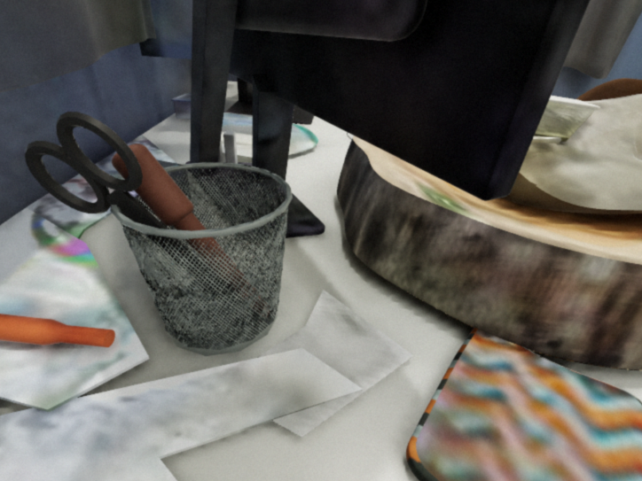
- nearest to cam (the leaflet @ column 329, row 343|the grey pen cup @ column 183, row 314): grey pen cup
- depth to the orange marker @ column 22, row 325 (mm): 162
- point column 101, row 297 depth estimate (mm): 200
